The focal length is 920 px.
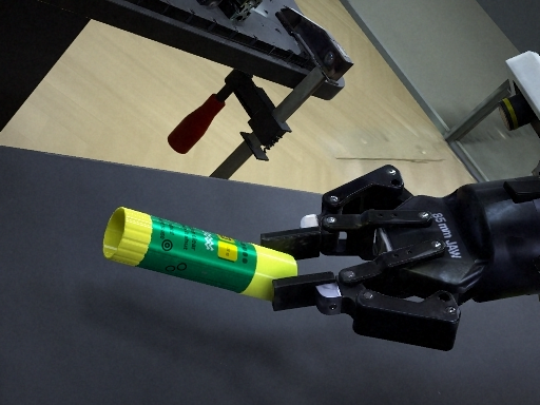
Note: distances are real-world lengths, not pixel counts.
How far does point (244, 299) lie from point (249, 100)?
16.34 inches

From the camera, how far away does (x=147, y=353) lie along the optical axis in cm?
52.6

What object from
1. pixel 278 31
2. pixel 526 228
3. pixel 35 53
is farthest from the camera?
pixel 278 31

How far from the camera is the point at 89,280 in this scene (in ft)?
1.75

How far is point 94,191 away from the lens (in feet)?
1.96

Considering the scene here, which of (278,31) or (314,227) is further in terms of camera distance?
(278,31)

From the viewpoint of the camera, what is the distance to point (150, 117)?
2318 millimetres

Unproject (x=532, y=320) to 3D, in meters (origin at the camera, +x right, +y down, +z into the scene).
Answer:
(0.284, 0.127, 0.997)

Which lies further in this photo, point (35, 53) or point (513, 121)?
point (35, 53)

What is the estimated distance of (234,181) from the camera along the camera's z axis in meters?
0.74

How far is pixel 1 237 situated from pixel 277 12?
21.59 inches

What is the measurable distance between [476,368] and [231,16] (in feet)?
1.29

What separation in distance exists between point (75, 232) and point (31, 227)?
32mm

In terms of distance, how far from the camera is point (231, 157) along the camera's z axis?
40.09 inches

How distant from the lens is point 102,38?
2.43m

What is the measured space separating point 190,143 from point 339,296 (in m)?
0.55

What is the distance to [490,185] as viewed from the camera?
56.2 cm

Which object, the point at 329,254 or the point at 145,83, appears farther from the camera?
the point at 145,83

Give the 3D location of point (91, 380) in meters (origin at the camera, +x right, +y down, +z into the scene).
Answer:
(-0.093, 0.093, 0.482)

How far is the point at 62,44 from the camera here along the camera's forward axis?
86.8 centimetres

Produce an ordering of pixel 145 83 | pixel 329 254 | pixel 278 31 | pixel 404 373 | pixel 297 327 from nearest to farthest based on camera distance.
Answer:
pixel 329 254, pixel 297 327, pixel 404 373, pixel 278 31, pixel 145 83

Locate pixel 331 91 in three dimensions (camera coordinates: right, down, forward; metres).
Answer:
(0.068, -0.123, 1.015)

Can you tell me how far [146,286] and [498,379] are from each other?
1.326 feet
